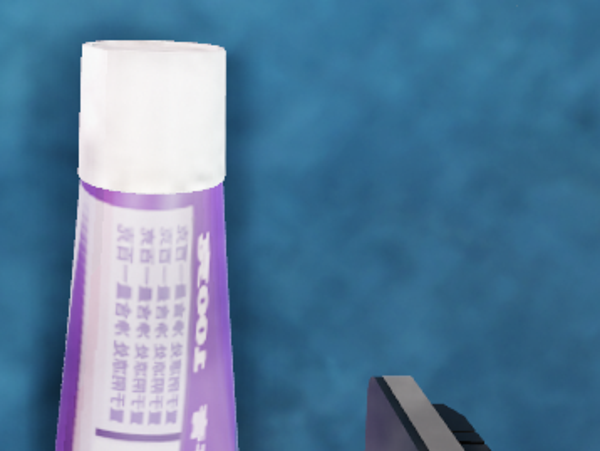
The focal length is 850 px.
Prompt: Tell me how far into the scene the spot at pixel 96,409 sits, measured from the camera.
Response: Depth: 192 millimetres.

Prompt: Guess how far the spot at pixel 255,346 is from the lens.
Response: It's about 219 millimetres away.

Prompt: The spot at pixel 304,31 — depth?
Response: 205 millimetres from the camera.

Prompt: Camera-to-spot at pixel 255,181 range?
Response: Depth: 210 millimetres.

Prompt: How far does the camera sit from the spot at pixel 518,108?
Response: 215 millimetres or so.

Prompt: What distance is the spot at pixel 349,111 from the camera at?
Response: Roughly 210 millimetres from the viewpoint.

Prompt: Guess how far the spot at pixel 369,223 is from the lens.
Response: Somewhere near 216 millimetres.

